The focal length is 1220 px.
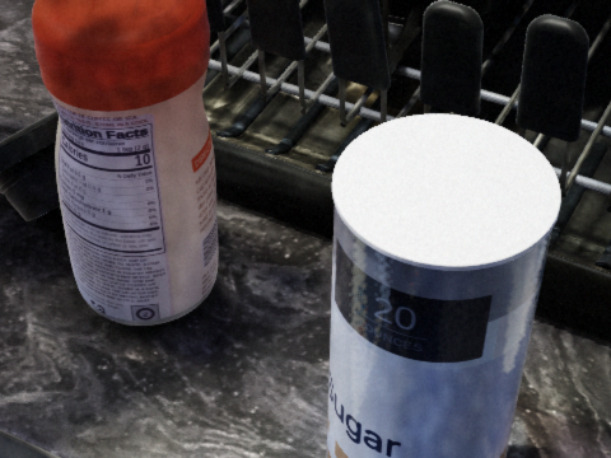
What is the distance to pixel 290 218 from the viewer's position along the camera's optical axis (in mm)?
651

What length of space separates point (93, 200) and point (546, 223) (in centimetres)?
22.3

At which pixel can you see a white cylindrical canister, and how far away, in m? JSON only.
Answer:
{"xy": [427, 211], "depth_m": 0.399}

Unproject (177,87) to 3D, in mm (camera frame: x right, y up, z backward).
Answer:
(-53, 59, -505)

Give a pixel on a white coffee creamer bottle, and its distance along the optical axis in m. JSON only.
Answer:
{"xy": [152, 177], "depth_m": 0.531}

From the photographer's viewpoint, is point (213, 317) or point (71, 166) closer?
point (71, 166)

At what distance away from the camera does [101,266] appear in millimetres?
567

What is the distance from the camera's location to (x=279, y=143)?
26.68 inches

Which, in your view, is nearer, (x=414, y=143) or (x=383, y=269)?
(x=383, y=269)

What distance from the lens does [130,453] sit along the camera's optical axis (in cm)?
54.8

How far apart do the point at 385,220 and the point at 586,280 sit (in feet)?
0.680

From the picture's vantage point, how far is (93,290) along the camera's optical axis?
0.585 m

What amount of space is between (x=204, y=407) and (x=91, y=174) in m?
0.122

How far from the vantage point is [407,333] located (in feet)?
1.343

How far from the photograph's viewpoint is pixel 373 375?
433mm

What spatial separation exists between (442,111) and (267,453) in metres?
0.244

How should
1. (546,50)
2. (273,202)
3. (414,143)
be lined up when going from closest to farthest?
(414,143), (546,50), (273,202)

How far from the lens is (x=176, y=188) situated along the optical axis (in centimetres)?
54.1

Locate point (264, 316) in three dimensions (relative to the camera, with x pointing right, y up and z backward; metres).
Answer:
(-0.021, -0.043, -0.608)
